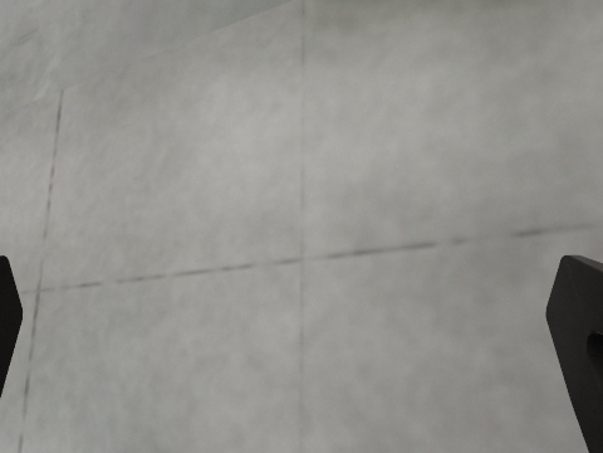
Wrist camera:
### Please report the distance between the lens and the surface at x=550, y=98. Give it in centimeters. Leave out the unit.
47.3

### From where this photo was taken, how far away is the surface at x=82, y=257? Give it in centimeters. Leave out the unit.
72.3

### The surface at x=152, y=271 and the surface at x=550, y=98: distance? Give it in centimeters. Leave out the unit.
42.3

